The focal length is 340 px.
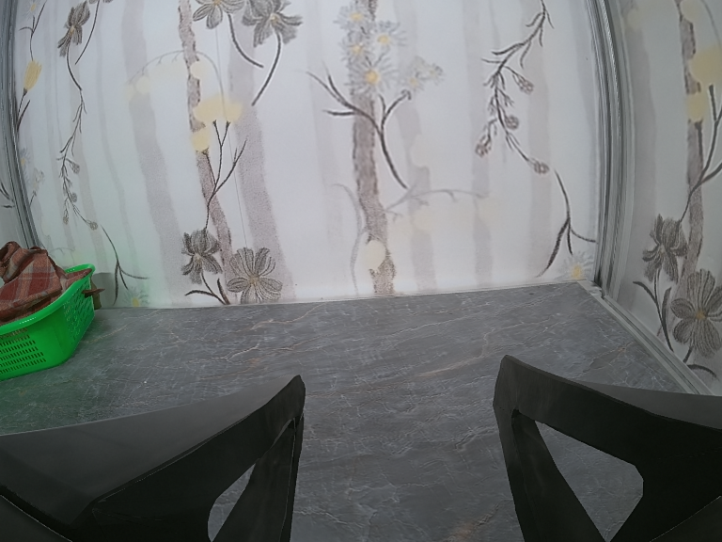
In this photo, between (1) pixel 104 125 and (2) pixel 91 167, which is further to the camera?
(2) pixel 91 167

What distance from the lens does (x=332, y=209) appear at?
0.500 m

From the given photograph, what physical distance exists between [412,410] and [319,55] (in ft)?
1.539

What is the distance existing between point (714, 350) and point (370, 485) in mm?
412

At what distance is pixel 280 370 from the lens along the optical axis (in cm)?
34.9

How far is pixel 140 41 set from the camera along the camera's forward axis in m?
0.405

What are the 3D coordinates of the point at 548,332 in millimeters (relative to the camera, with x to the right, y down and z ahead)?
(221, 73, 351)

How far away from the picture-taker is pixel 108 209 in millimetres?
525

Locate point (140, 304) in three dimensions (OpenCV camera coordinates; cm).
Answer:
(-45.3, 6.9, 58.7)

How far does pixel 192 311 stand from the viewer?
504 mm

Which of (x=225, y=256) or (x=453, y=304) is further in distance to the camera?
(x=225, y=256)

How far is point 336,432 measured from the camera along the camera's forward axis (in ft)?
0.857

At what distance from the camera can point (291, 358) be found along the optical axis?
0.367m

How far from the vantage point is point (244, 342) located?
40.6 centimetres

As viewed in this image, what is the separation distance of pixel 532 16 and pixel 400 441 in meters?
0.577

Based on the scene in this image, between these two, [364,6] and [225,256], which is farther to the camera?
[225,256]

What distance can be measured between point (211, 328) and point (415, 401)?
0.309 m

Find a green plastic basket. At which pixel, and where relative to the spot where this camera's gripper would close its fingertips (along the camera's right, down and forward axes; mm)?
(43, 323), offset (-465, 39, 238)
